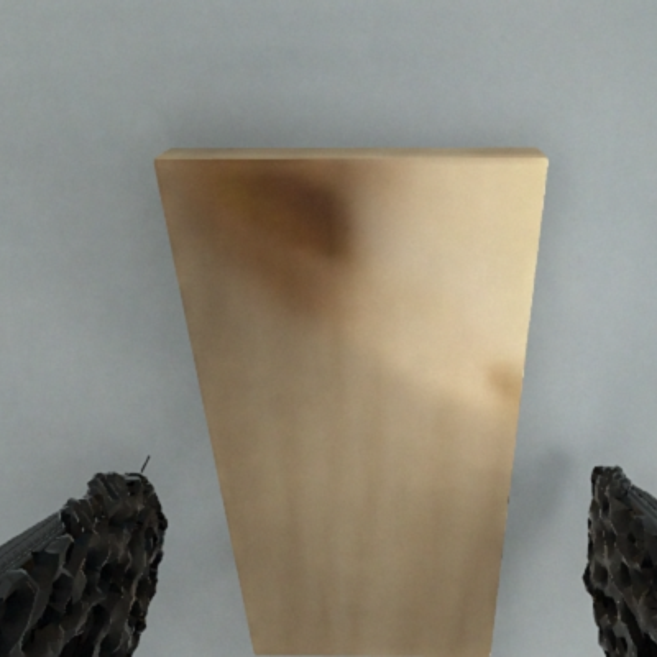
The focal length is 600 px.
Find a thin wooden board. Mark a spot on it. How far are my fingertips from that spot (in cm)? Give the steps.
Where the fingertips would meet: pixel (370, 503), depth ≈ 9.2 cm
Thin wooden board: pixel (306, 357), depth ≈ 8.4 cm
Forward = object depth − fingertip depth = 8.4 − 9.2 = -0.8 cm
Right of the fingertips ≈ -0.9 cm
Down from the fingertips ≈ -2.3 cm
Straight-line distance = √(forward² + right² + down²) = √((-0.8)² + (-0.9)² + (-2.3)²) = 2.6 cm
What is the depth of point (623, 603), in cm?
7.8
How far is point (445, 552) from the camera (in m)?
0.103
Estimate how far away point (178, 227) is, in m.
0.075
